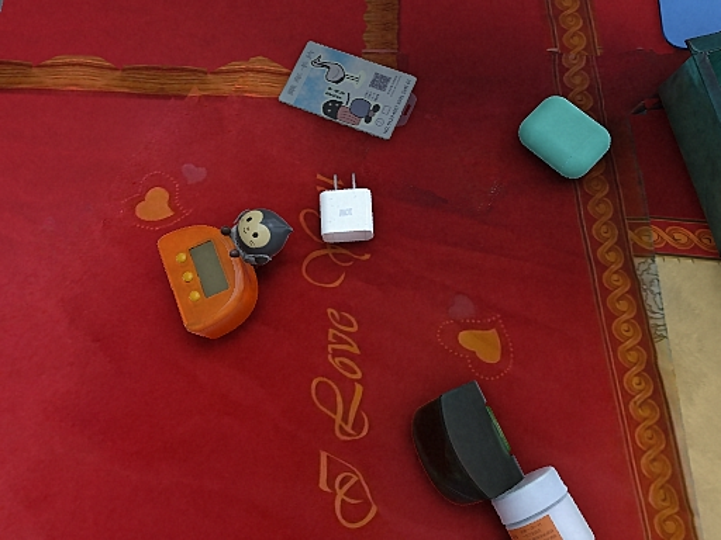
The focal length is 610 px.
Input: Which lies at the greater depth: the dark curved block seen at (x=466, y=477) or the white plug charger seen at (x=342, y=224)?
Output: the white plug charger
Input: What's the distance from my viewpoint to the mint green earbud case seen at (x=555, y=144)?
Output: 41.2cm
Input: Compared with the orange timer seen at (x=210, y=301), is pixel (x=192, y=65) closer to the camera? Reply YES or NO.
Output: NO
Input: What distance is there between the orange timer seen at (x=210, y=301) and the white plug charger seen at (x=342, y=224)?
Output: 9.9cm
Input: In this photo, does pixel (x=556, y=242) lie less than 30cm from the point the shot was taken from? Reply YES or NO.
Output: NO
